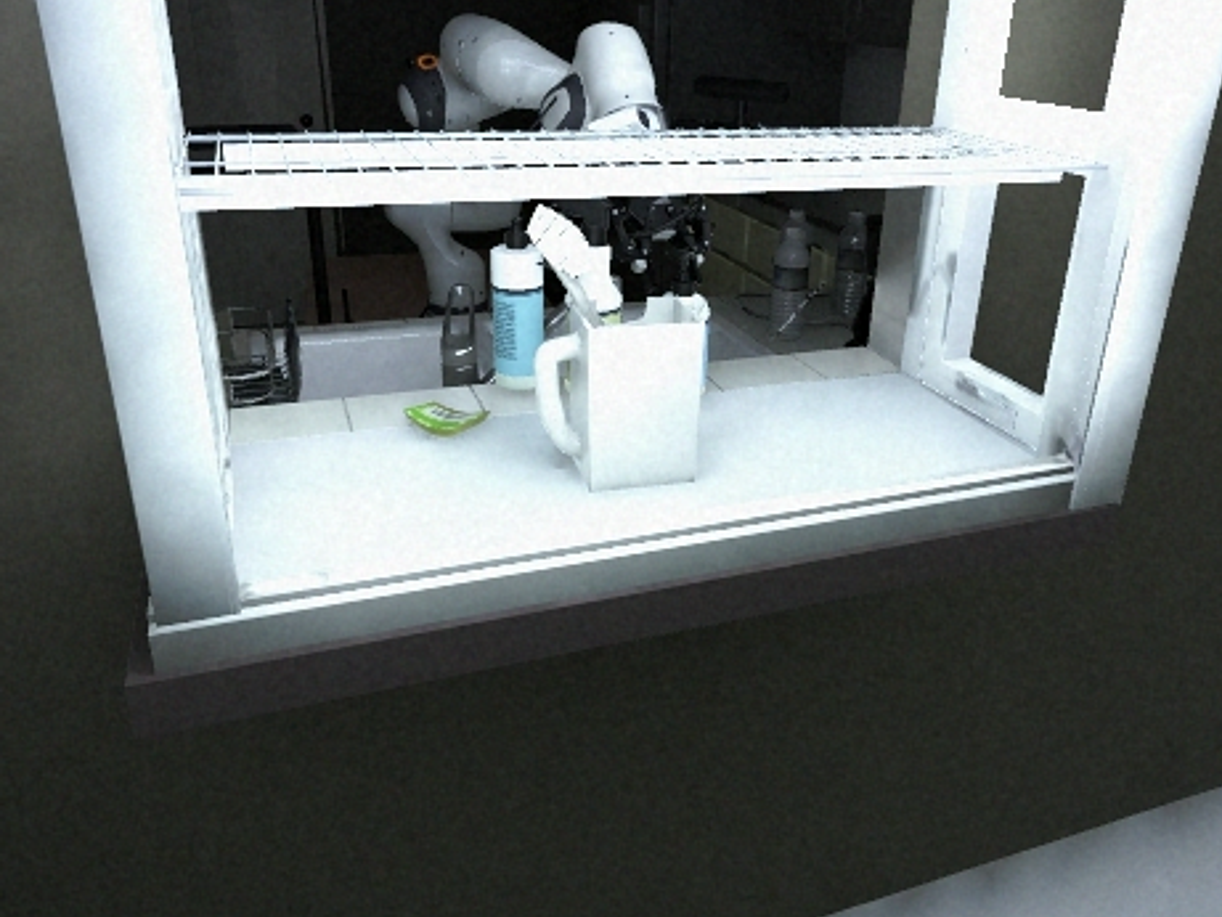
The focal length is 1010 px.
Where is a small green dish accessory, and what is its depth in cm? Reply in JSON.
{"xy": [430, 420], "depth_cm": 113.4}
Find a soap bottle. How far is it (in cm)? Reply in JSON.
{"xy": [518, 322], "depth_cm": 123.3}
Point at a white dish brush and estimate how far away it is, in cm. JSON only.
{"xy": [560, 239], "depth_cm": 100.6}
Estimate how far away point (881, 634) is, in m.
1.576
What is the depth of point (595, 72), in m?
1.247
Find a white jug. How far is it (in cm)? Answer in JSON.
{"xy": [616, 438], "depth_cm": 101.0}
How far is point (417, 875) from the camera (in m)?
1.412
